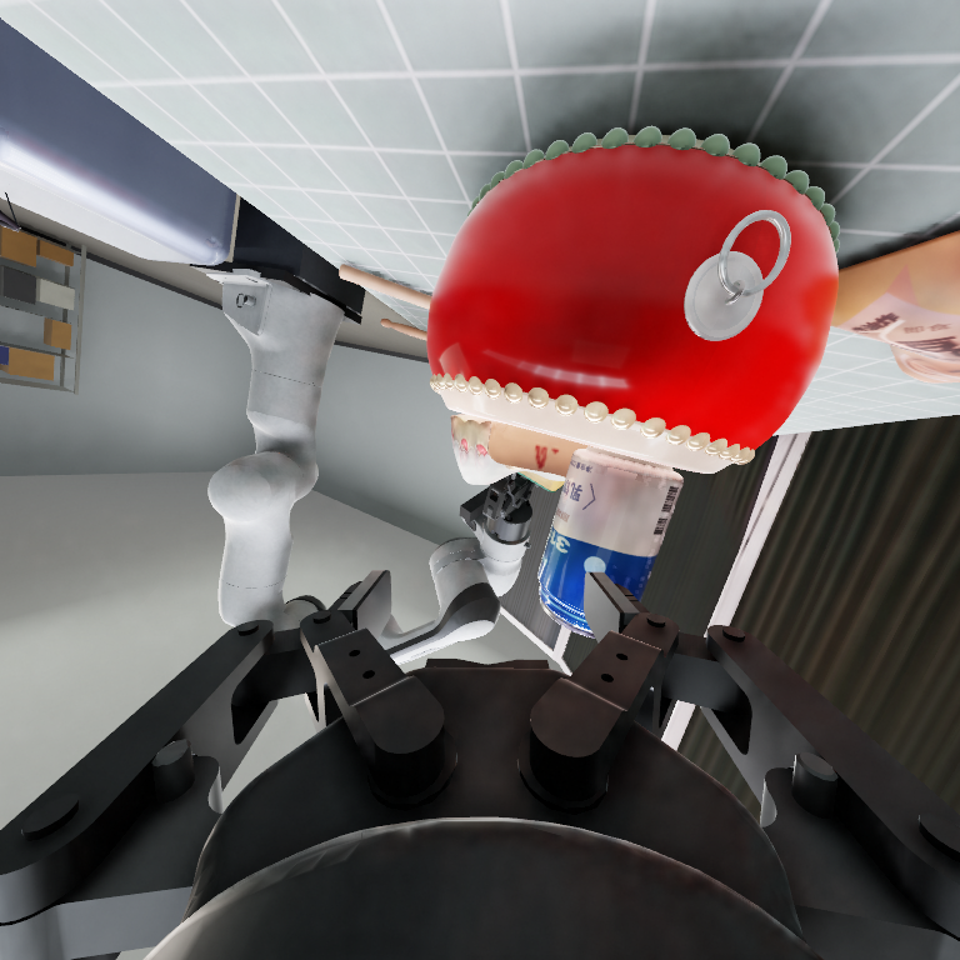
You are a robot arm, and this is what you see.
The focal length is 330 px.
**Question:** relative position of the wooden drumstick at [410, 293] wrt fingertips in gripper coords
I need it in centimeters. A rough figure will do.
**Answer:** 9 centimeters left / 24 centimeters up / 27 centimeters forward.

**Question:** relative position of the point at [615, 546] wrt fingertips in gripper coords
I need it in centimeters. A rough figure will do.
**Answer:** 7 centimeters right / 1 centimeter up / 4 centimeters forward.

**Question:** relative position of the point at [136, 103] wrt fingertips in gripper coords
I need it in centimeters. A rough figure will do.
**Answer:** 22 centimeters left / 28 centimeters up / 9 centimeters forward.

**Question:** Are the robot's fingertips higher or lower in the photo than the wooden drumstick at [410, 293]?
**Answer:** In the photo, the robot's fingertips appear lower than the wooden drumstick at [410, 293].

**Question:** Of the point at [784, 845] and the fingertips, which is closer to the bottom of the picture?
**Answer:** The point at [784, 845] is nearer the bottom of the picture than the fingertips.

